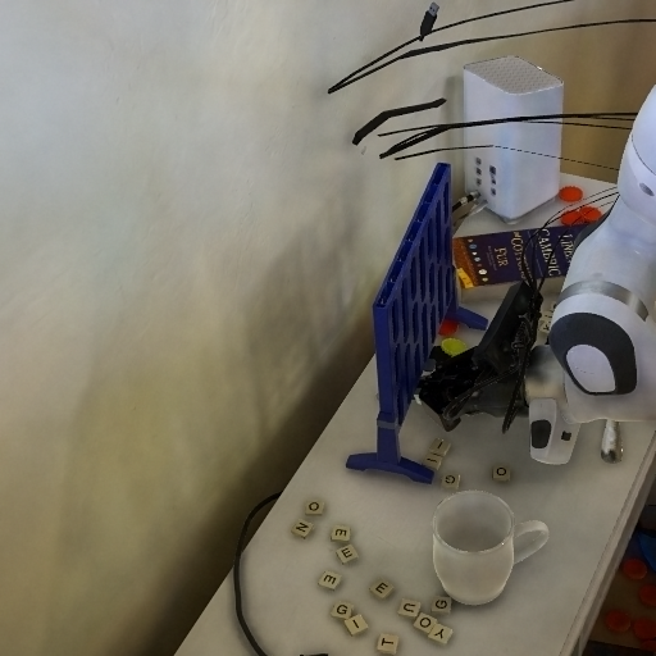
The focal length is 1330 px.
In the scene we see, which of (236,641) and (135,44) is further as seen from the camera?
(236,641)

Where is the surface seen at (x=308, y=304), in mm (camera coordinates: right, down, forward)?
(-24, -28, 1578)

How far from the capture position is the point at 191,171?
4.162 ft

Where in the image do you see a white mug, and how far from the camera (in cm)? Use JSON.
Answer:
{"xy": [486, 560], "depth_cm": 129.6}

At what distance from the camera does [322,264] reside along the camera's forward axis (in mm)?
1581

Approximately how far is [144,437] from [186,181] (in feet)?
0.861

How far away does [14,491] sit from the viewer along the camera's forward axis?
1.162 metres

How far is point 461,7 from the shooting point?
1733mm

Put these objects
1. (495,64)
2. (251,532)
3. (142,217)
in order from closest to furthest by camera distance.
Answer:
(142,217)
(251,532)
(495,64)

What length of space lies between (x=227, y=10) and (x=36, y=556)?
537 millimetres

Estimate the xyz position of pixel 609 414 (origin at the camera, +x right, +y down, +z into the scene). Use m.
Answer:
(0.297, 0.091, 1.402)

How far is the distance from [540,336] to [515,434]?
6.76 inches

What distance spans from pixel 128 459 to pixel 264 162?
0.339m

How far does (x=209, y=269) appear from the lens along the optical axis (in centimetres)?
135.1

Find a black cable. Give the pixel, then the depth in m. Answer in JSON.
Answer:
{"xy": [260, 505], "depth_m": 1.484}

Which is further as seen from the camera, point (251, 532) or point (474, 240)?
point (474, 240)

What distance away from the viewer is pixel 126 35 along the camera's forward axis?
44.04 inches

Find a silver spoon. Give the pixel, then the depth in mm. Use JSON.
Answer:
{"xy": [613, 452], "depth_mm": 1495}

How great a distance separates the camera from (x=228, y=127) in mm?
1306

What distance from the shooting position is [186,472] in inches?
56.25
